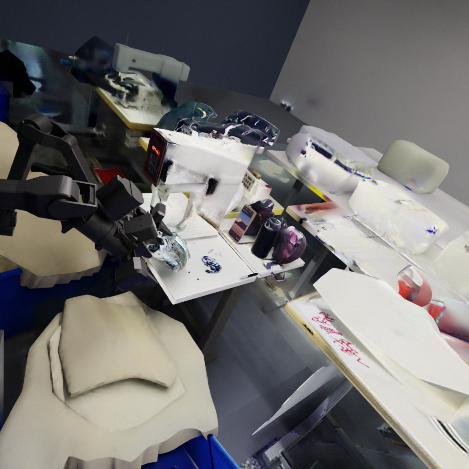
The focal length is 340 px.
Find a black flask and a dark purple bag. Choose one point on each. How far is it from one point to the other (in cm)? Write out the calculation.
Black flask: at (263, 251), depth: about 145.4 cm
Dark purple bag: at (286, 244), depth: about 141.3 cm
Gap in the image plane: about 9.7 cm
Depth gap = 145.4 - 141.3 = 4.1 cm
Distance = sqrt(gap in the image plane^2 + depth gap^2) = sqrt(9.7^2 + 4.1^2) = 10.5 cm
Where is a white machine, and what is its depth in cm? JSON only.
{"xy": [175, 156], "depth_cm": 108.9}
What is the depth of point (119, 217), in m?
0.626
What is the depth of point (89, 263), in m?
1.525
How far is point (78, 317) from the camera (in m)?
1.130
